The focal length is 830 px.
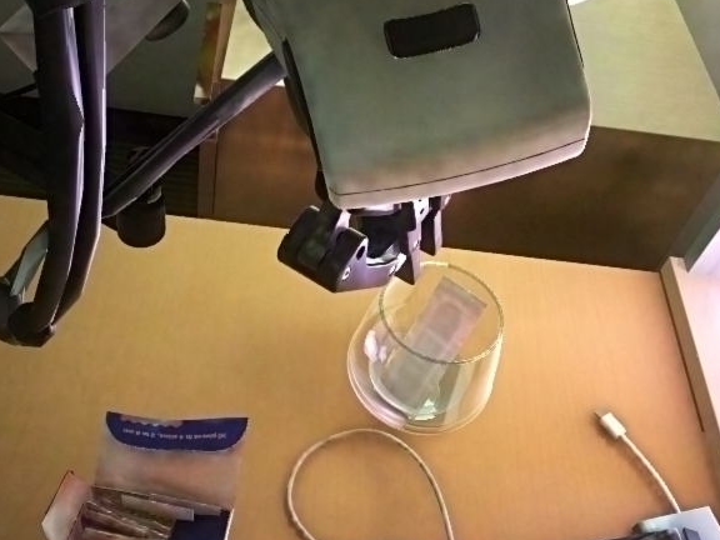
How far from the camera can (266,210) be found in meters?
0.966

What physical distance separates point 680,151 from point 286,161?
423mm

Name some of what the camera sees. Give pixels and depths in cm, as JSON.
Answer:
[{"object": "bandage strips", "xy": [158, 508], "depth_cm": 39.4}, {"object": "white cable", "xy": [305, 534], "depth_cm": 50.2}]

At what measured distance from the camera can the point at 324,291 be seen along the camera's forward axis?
62.6 centimetres

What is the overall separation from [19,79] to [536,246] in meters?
1.168

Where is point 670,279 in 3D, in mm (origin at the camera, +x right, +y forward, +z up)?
(249, 675, -7)

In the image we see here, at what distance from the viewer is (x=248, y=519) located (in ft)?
1.660

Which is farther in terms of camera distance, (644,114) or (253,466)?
(644,114)

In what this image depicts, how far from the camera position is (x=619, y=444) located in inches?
22.92

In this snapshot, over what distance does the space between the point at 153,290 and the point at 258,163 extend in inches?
13.27

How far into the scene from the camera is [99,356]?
0.560 m

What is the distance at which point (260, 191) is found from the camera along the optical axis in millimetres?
943

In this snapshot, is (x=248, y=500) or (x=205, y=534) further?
(x=248, y=500)

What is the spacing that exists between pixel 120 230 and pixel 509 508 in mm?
300

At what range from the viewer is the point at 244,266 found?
0.629m

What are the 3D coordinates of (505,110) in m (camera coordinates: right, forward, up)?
(0.032, 0.185, 0.036)

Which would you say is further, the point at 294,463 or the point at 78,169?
the point at 294,463

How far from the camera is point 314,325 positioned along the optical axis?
1.985ft
